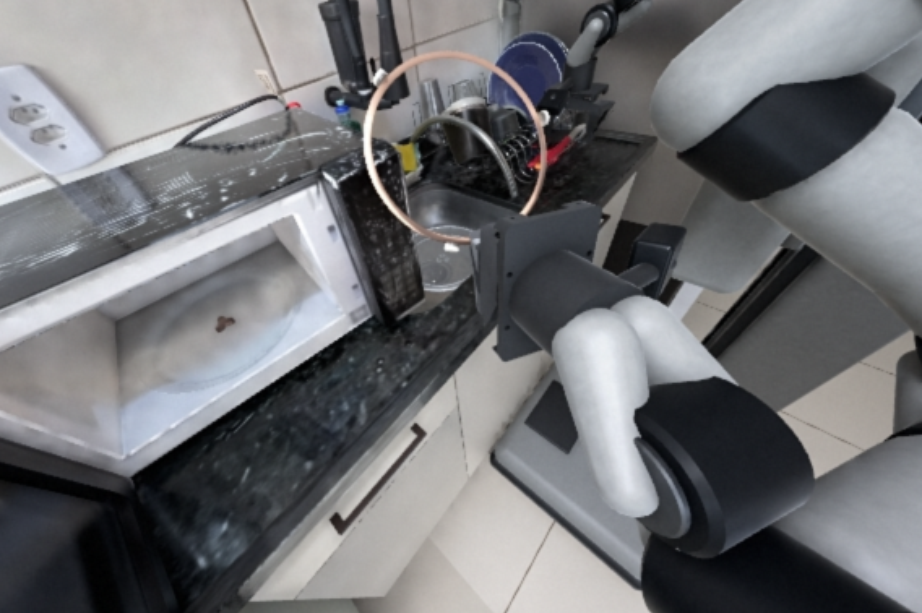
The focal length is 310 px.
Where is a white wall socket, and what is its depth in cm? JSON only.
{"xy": [65, 138], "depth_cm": 45.9}
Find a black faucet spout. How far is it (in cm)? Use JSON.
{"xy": [390, 62], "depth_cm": 47.0}
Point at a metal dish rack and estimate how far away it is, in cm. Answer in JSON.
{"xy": [450, 119], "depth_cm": 71.8}
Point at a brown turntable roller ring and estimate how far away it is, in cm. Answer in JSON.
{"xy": [539, 120], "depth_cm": 29.7}
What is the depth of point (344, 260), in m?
0.431
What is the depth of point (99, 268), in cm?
26.5
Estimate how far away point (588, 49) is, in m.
0.542
